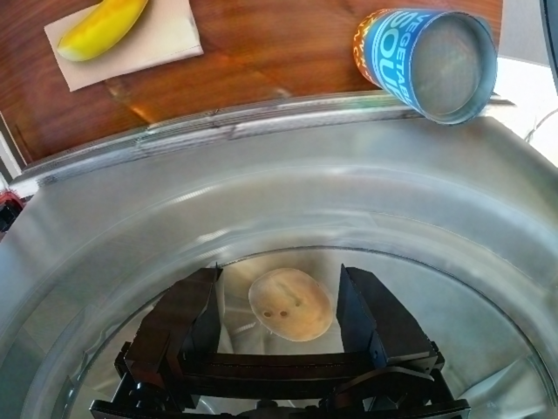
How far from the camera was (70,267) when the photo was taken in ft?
0.360

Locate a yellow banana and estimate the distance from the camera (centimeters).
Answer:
[87,42], 12.5 centimeters

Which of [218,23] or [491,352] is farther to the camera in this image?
[218,23]

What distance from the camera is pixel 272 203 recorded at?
152 mm

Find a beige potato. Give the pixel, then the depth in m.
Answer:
[276,308], 0.140 m

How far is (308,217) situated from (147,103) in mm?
148

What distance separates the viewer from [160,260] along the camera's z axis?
0.140 meters

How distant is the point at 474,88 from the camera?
0.132 metres

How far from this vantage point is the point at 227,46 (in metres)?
0.172

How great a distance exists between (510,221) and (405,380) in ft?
0.325

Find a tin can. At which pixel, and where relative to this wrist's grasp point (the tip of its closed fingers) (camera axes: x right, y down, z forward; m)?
(373, 52), offset (0.057, -0.128, 0.038)

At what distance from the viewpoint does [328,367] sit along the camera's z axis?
69 millimetres

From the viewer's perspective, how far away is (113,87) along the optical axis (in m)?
0.176

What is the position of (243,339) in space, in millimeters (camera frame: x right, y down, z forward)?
(-25, 92, 187)

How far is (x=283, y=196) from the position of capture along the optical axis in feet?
0.493

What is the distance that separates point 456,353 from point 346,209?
11.9 centimetres

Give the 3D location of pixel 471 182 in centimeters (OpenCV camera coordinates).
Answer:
(9.4, -1.3, 11.7)

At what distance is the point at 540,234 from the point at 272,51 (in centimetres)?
19.4

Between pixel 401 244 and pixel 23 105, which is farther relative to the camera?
pixel 23 105

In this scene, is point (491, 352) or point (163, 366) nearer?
point (163, 366)
